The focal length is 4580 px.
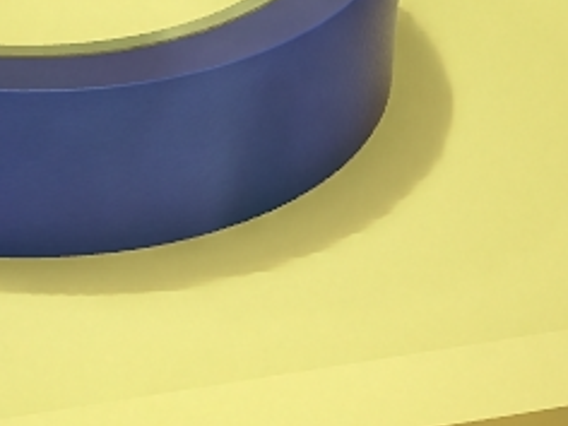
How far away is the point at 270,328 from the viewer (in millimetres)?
533

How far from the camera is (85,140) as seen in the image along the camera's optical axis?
0.536m

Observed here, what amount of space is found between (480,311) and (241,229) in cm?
3.2

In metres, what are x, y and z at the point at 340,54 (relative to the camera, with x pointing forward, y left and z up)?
(0.553, -0.007, 0.019)

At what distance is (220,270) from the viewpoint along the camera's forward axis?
1.781 ft

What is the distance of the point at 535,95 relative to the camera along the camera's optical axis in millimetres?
581

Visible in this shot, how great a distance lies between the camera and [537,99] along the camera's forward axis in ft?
1.902

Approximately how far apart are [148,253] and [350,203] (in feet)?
0.091

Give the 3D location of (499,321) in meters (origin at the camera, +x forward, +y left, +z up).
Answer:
(0.537, -0.025, -0.013)

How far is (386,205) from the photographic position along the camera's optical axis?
557mm

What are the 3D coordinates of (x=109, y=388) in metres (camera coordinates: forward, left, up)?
(0.521, 0.020, -0.020)

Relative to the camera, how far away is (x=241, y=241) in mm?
549

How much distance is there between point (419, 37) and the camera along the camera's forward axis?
592 millimetres

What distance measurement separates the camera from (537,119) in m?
0.576
